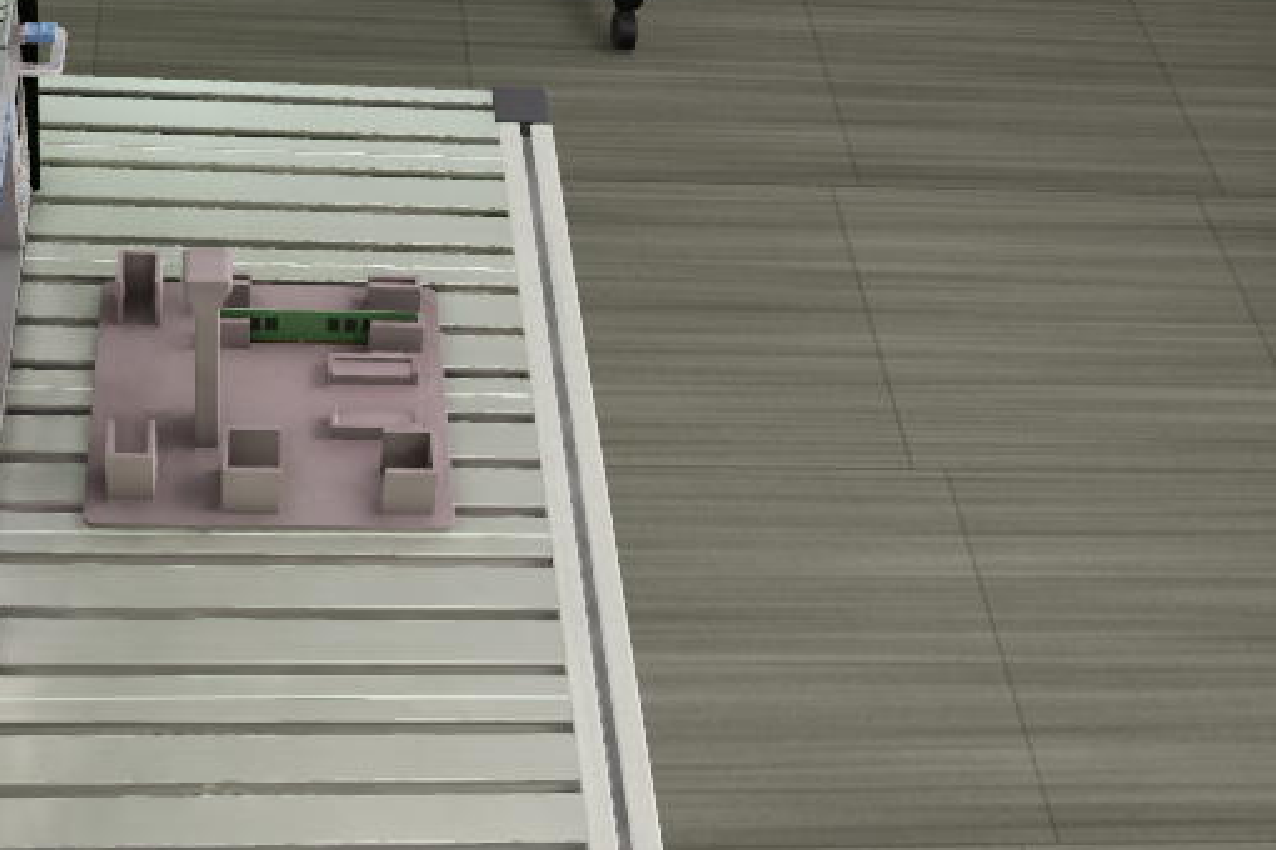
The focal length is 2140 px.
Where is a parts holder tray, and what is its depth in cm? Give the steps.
Location: (319, 451)
Endpoints: (93, 388), (444, 388)
Span in pixels = 444 − 93 = 351 px
Real span ≈ 21.9 cm
Distance from the camera = focal length × real span / span in pixels = 2140 × 21.9 / 351 = 133.5 cm
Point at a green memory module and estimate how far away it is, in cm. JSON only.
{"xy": [336, 333], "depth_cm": 136.3}
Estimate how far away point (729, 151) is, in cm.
282.8
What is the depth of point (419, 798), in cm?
114.2
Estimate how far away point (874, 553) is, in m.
2.354
